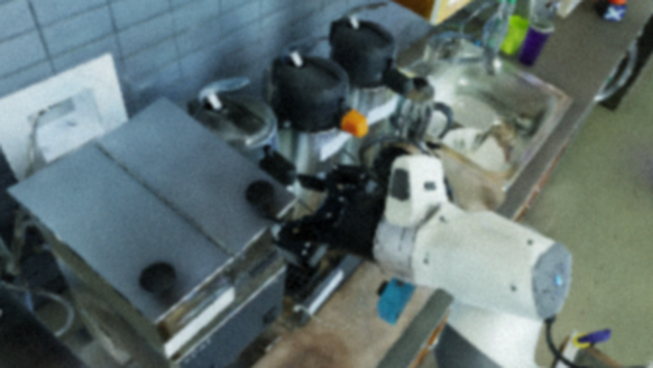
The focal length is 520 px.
How far away does pixel (x=167, y=26) sit from the point where this was shot?
A) 0.90 meters
B) 0.09 meters
C) 0.41 meters
D) 0.19 meters
A

How far away does pixel (x=448, y=99) sit from the point where this was shot?
A) 8.40 meters
B) 3.84 meters
C) 1.75 meters
C

How far away does pixel (x=86, y=188) sit from the point where this was shot?
A) 0.71 meters
B) 1.01 meters
A

How far away does pixel (x=248, y=47) sit from the point where this was shot?
A) 1.08 meters
B) 2.95 meters
C) 4.86 meters
D) 1.79 meters
A

How far away does pixel (x=322, y=86) sit from the point where this was shot?
A) 0.52 meters
B) 1.70 meters
C) 3.08 meters
D) 0.94 meters
D

How far away does pixel (x=183, y=130) sit from the point where this was shot?
A) 0.49 meters
B) 0.76 meters
B

please estimate depth for pixel (x=111, y=334)
A) 0.88 meters
B) 3.33 meters
C) 1.71 meters
D) 6.49 meters
A

